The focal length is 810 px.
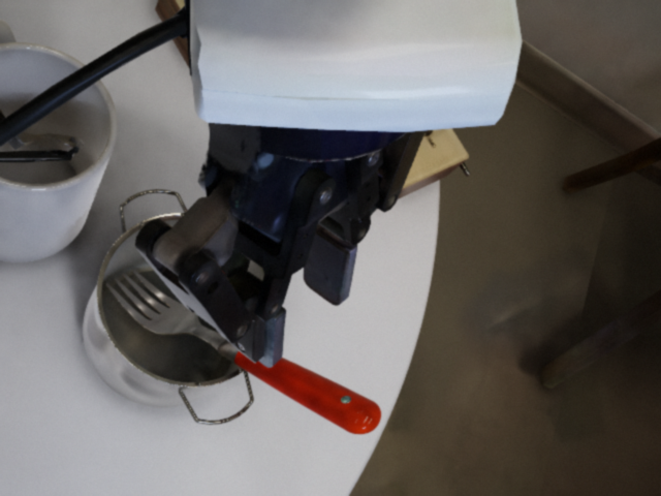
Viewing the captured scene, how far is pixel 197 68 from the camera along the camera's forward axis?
0.149 meters

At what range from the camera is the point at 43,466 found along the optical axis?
426mm

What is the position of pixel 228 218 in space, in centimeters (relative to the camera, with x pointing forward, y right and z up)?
(24.9, -3.1, 0.9)

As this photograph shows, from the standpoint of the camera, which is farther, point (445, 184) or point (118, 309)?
point (445, 184)

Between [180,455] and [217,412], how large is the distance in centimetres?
3.3

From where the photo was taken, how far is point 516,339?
4.961ft

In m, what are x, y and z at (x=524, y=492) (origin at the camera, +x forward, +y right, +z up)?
(1.396, 0.332, -0.419)

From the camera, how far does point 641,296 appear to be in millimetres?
1685

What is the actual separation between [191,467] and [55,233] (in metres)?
0.150

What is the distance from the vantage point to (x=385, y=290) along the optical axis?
0.553 m

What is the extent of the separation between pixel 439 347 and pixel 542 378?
0.700ft

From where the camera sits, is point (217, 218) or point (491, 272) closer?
point (217, 218)

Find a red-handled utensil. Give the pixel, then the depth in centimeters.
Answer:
(365, 414), 36.2 centimeters

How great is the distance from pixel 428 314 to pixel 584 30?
0.657 meters

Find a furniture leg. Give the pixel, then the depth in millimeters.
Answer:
(600, 347), 1371 millimeters

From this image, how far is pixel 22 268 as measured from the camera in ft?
1.507

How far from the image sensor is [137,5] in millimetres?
557

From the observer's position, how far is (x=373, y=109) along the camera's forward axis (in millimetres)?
156

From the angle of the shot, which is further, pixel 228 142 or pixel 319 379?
pixel 319 379
